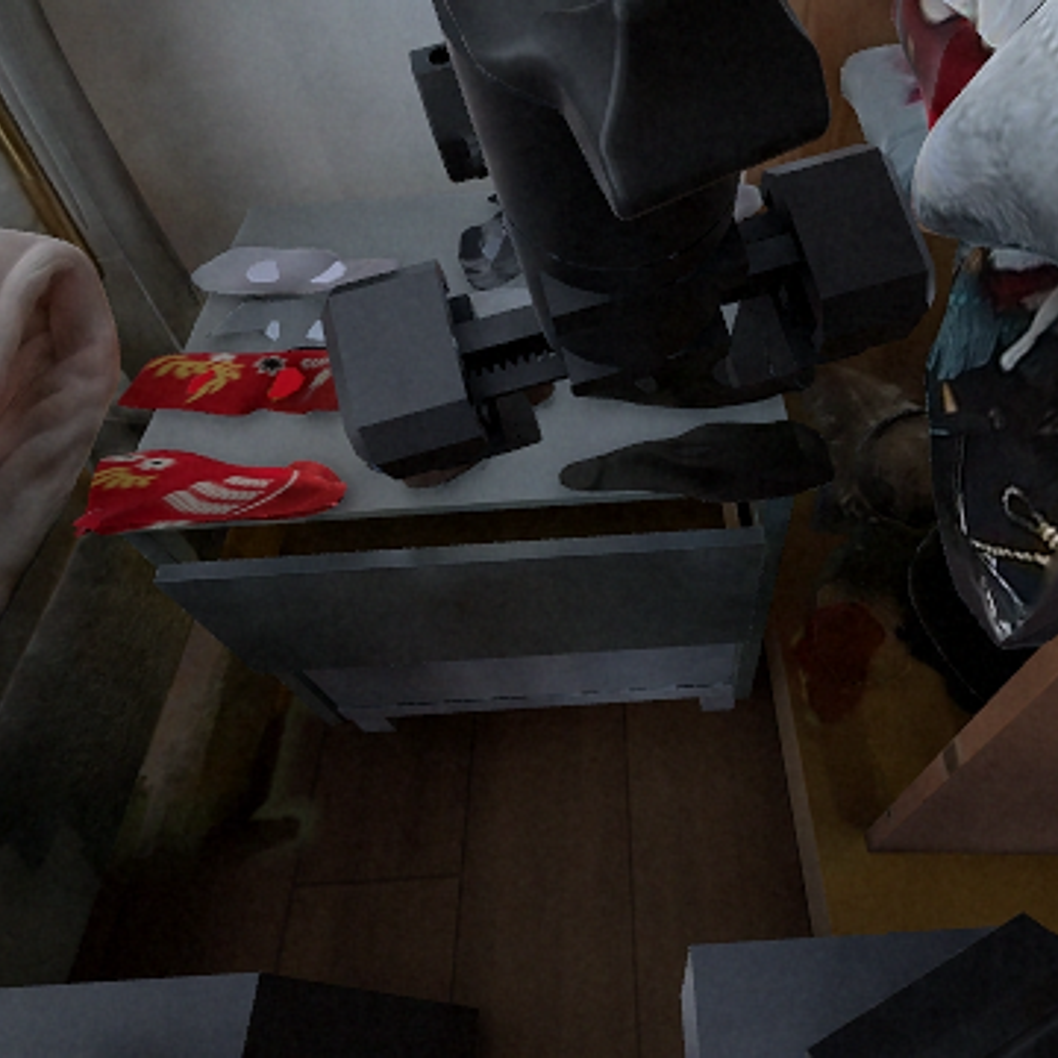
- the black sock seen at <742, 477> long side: 15.2 cm
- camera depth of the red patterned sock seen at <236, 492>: 44.0 cm
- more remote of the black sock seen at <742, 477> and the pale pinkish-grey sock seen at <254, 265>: the pale pinkish-grey sock
